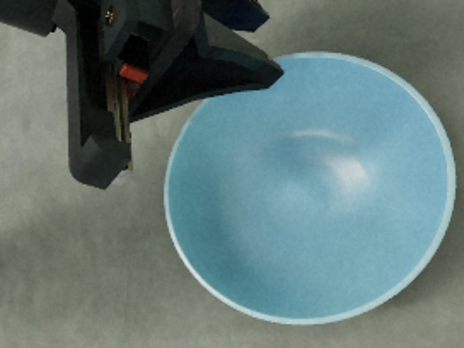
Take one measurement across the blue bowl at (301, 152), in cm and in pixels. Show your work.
Actual size ≈ 13.4 cm
Edges: (186, 265), (436, 115)
Size in pixels = √((436 - 186)² + (265 - 115)²) = 292 px
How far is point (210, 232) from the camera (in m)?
0.229
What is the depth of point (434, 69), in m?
0.214
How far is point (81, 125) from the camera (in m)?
0.096
